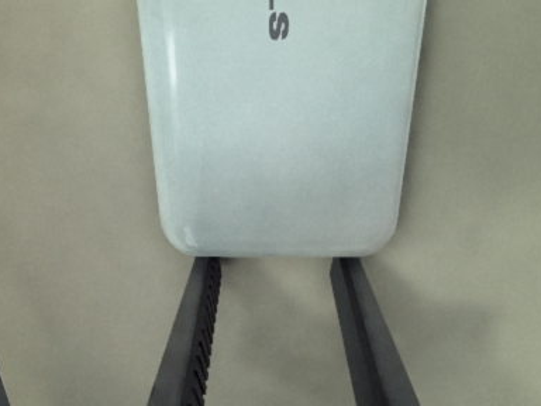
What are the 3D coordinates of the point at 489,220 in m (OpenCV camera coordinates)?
(0.099, 0.008, 0.136)

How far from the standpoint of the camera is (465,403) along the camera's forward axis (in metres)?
0.163

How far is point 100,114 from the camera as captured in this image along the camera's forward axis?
0.121 metres

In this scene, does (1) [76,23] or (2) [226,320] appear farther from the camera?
(2) [226,320]

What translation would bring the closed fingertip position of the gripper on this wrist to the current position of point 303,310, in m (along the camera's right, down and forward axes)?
(0.014, 0.030, 0.014)

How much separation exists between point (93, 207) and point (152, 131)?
0.057 metres

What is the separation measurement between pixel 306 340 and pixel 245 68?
0.129 m

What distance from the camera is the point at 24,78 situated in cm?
11.7

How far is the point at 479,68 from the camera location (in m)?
0.120

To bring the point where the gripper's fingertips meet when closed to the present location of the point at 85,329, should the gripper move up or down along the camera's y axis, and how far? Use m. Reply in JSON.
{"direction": "down", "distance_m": 0.040}

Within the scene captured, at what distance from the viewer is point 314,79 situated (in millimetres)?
92

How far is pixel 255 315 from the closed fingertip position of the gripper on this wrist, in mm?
37

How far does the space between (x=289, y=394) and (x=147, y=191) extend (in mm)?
130

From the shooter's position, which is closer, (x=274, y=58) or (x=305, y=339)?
(x=274, y=58)

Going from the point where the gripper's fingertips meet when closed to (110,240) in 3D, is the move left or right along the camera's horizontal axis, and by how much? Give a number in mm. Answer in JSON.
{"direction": "left", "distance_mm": 77}

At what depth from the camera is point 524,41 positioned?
11.7 cm

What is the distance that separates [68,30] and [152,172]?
0.204ft

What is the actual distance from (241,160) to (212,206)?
0.020m

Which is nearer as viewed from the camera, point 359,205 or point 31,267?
point 359,205

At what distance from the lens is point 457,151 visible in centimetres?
12.8

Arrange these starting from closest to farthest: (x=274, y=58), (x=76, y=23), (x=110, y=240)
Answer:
(x=274, y=58), (x=76, y=23), (x=110, y=240)

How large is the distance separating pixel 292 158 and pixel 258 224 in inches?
1.04

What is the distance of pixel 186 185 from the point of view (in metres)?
0.101

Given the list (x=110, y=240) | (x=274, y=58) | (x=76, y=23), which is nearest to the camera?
(x=274, y=58)

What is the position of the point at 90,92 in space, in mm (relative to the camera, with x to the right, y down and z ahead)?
(-73, -45, 119)

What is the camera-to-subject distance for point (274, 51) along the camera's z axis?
0.090m

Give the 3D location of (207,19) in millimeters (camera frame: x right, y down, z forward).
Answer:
(-19, -54, 87)
